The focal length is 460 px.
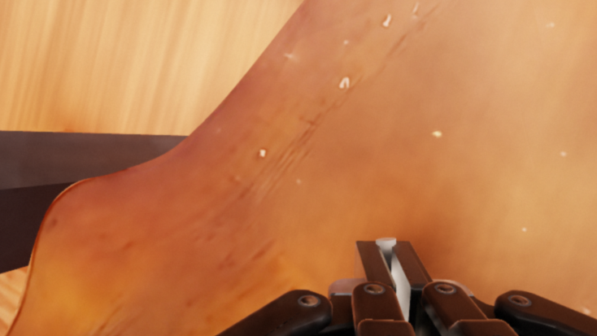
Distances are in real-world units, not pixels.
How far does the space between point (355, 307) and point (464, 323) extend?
0.092 ft

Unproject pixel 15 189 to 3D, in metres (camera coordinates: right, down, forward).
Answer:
(-0.276, 0.022, 0.462)

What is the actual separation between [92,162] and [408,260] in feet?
1.775

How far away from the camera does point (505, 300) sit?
0.382 feet

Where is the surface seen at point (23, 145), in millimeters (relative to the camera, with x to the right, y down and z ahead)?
(-317, -26, 548)

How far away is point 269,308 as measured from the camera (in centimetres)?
11.3

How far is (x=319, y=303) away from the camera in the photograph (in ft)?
0.383

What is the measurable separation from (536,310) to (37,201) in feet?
1.672

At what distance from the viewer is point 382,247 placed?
0.160 metres

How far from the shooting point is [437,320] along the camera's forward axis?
0.111m

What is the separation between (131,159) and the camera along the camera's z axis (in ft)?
2.194

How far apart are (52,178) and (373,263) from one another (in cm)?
46.8

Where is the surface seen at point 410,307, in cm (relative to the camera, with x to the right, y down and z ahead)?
(3.3, 4.1, 13.2)

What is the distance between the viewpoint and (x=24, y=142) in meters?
0.555

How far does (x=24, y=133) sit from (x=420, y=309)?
1.921 feet

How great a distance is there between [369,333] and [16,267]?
548mm

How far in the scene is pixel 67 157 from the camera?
575 millimetres

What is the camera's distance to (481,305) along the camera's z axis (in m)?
0.125
